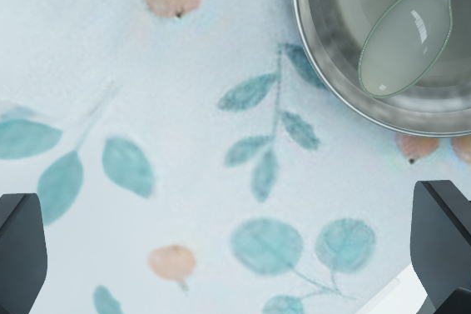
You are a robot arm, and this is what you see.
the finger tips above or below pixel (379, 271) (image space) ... Above.
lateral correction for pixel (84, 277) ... Left.
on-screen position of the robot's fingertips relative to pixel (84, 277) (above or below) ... Above.
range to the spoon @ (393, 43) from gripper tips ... 5.8 inches.
